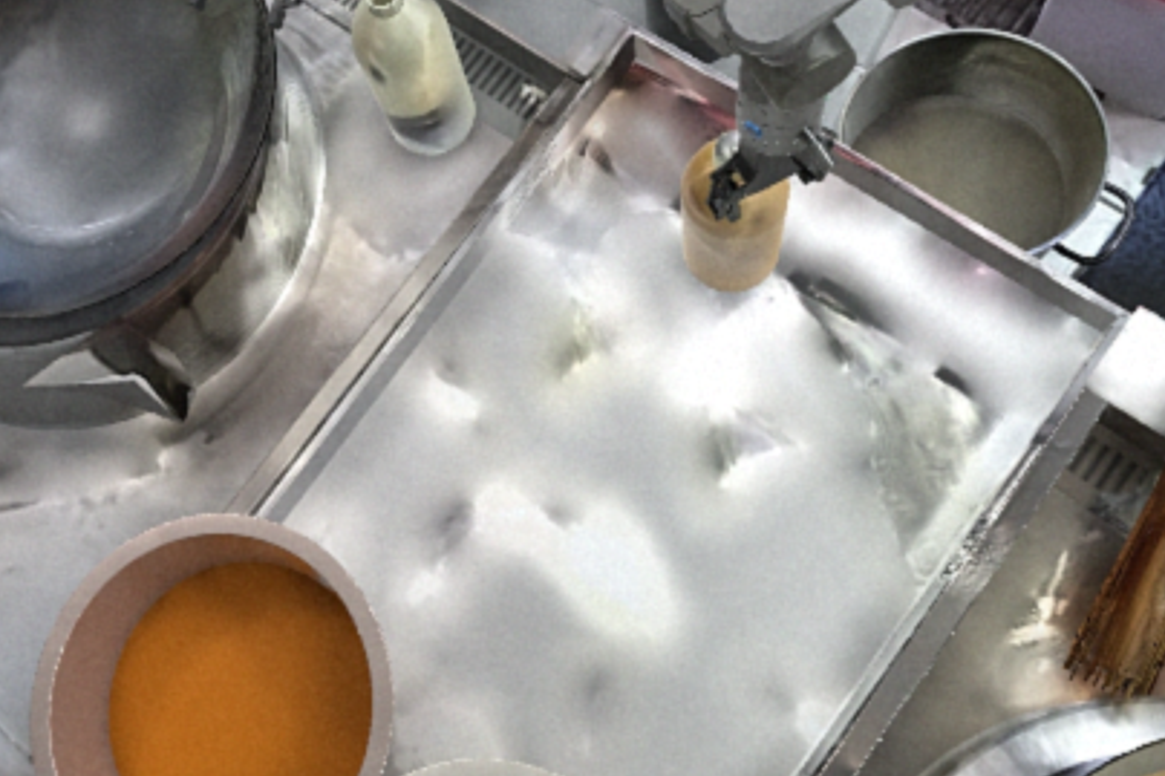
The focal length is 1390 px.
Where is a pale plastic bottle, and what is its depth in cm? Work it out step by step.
Location: (402, 62)
Edge pixels: (369, 86), (455, 46)
Apparent span = sqrt((455 - 369)**2 + (86 - 46)**2) = 95 px
Physical span ~ 9.0 cm
Distance from the camera = focal length * physical span / apparent span = 1390 * 9.0 / 95 = 131.7 cm
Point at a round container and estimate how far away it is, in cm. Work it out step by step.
Location: (162, 734)
Edge pixels: (29, 713), (394, 713)
Apparent span = 394 - 29 = 365 px
Physical span ~ 30.1 cm
Distance from the camera = focal length * physical span / apparent span = 1390 * 30.1 / 365 = 114.6 cm
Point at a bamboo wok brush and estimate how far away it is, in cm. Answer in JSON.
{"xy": [1126, 615], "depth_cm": 112.2}
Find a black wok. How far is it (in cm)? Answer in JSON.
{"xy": [59, 137], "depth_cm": 145.3}
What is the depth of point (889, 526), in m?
1.24
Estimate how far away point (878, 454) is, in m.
1.26
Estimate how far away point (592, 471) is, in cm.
130.6
